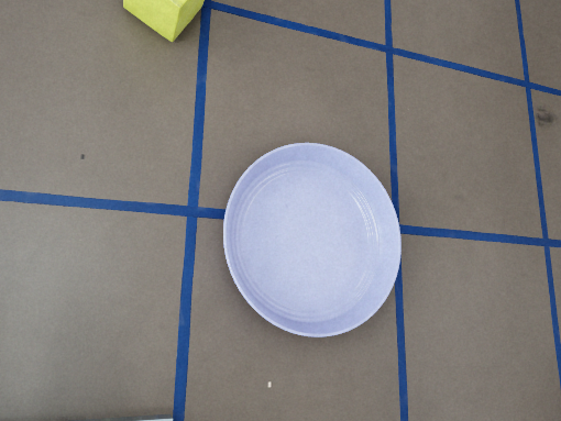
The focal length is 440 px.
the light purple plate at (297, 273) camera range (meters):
0.45
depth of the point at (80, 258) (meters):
0.39
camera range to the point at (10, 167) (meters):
0.38
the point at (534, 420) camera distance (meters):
0.53
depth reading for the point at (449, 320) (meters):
0.51
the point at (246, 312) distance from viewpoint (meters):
0.43
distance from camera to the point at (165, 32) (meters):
0.45
